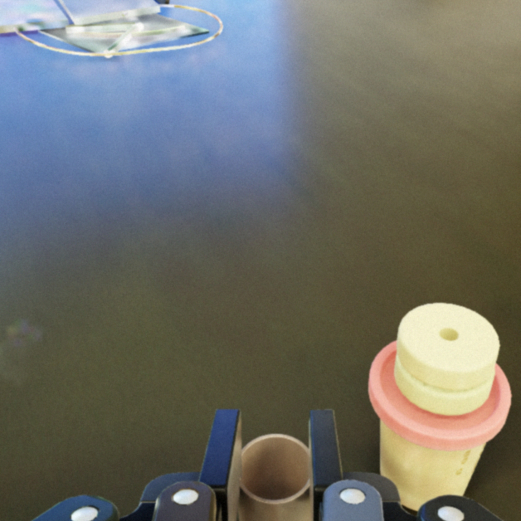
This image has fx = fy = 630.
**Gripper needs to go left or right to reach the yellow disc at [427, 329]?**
Right

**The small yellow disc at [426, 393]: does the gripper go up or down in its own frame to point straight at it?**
Down

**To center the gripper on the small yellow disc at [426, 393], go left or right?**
Right

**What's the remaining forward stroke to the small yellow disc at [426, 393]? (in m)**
0.052 metres

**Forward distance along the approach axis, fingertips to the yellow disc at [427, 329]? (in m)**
0.066 metres

